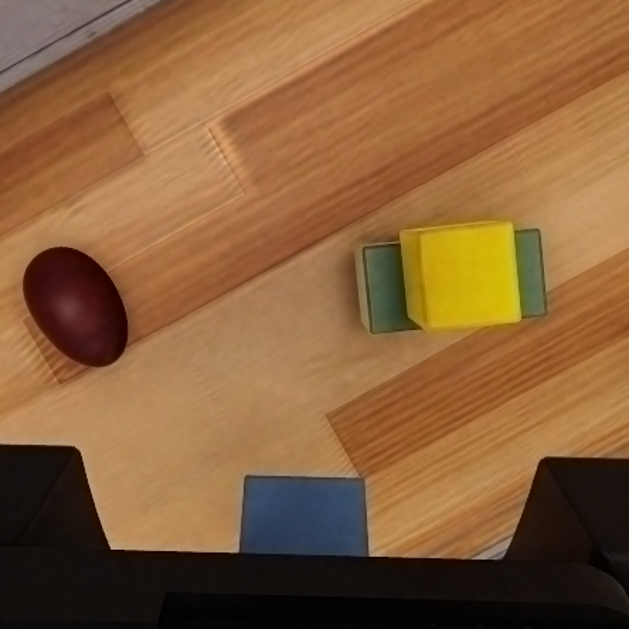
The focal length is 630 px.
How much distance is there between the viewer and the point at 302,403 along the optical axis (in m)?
0.247

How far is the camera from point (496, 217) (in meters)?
0.241

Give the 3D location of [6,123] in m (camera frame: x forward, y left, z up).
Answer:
(0.229, 0.117, 0.072)

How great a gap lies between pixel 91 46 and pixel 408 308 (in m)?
0.153

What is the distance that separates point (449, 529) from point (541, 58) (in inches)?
7.30

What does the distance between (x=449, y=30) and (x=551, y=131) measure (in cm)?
5.5

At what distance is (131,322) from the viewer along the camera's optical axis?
0.788 ft

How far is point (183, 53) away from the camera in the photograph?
22.8 centimetres

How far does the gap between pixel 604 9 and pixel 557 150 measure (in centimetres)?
5.6

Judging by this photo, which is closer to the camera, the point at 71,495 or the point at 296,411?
the point at 71,495

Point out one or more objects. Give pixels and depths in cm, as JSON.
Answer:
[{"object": "dark red egg", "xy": [99, 326], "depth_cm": 22.8}, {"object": "yellow cube", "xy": [480, 288], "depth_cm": 18.4}, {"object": "green arch block", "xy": [374, 274], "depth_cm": 21.1}]

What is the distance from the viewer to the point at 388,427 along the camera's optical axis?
0.250 metres

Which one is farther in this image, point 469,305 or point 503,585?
point 469,305

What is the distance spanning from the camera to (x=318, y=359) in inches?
9.65

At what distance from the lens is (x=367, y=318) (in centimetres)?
21.7

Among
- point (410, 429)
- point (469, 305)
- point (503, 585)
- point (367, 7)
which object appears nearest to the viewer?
point (503, 585)

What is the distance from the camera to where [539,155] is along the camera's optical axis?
0.781ft

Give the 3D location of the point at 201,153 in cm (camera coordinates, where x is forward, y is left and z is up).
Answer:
(23.3, 4.3, 6.1)
